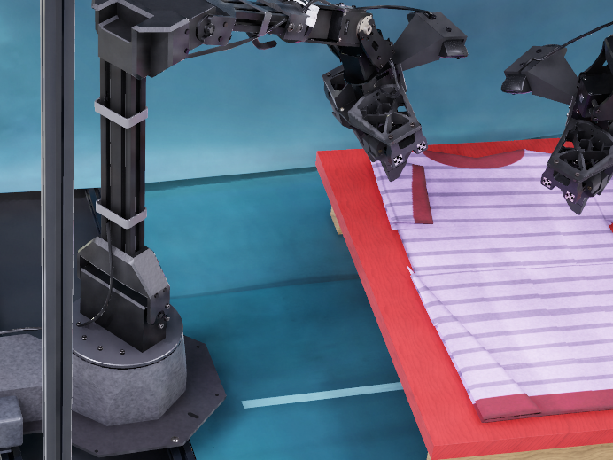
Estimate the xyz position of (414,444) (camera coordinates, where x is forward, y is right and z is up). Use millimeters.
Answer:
(1807, 112, -223)

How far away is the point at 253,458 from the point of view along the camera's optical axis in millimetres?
1770

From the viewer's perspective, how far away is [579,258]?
194.8cm

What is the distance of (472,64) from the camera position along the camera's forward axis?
219.9 cm

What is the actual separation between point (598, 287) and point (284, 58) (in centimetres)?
48.3

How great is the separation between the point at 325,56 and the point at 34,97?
35.7cm

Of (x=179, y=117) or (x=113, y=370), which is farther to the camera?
(x=179, y=117)

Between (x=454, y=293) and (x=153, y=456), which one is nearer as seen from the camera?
(x=153, y=456)

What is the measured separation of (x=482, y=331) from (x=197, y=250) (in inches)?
15.31

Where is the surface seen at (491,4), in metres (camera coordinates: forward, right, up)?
(2.154, 0.229, 0.279)

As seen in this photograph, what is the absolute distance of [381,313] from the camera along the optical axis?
1846 mm

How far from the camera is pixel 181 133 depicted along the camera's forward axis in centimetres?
211.9

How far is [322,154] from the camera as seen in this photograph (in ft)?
6.823

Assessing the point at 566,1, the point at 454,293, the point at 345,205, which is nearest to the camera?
the point at 454,293

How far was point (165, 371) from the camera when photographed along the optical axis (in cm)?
172.9

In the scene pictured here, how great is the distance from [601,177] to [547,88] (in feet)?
0.366

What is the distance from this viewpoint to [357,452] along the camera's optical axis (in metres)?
1.790
